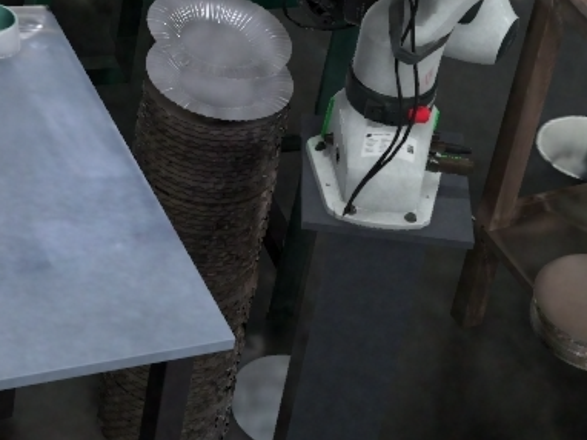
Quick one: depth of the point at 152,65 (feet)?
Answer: 10.4 feet.
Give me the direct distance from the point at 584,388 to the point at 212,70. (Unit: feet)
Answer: 3.6 feet.
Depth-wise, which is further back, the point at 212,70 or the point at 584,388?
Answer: The point at 584,388.
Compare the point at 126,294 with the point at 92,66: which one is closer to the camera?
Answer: The point at 126,294.
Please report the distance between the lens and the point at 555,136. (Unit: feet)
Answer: 14.5 feet.
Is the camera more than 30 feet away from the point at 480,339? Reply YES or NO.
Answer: NO.
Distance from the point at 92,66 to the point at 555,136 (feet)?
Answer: 3.2 feet.
